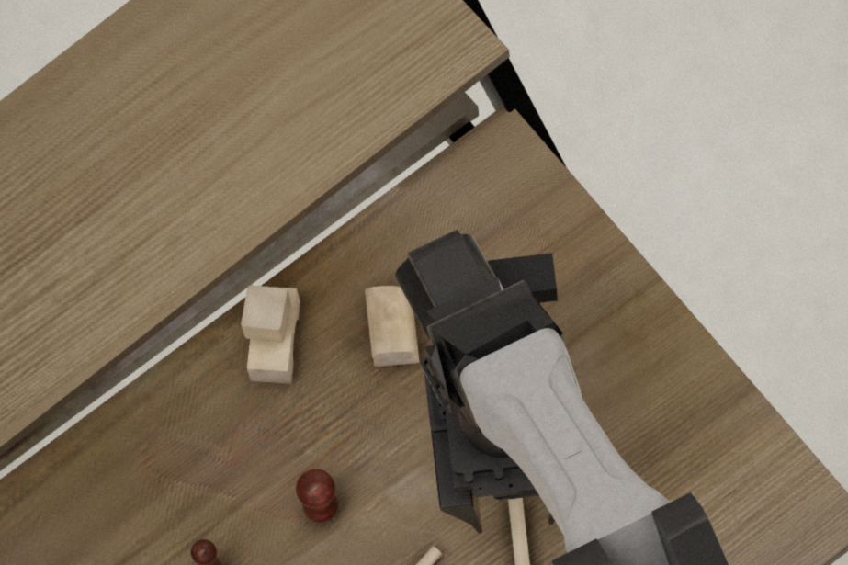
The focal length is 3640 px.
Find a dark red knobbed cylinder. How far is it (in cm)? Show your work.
Location: (310, 487)
Opposite edges: (301, 502), (335, 488)
Size in pixels = √((335 − 301)² + (502 − 488)²) = 37 px
True size ≈ 2.5 cm
Distance from the camera = focal length × true size ÷ size in pixels = 3640 × 2.5 ÷ 37 = 245.9 cm
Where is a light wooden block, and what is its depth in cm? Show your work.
Location: (392, 331)
Opposite edges: (387, 285), (396, 364)
Size in pixels = √((396 − 387)² + (364 − 285)²) = 80 px
True size ≈ 5.6 cm
Distance from the camera = focal length × true size ÷ size in pixels = 3640 × 5.6 ÷ 80 = 254.8 cm
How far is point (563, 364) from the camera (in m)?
2.181
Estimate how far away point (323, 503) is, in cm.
248.9
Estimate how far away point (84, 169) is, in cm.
248.6
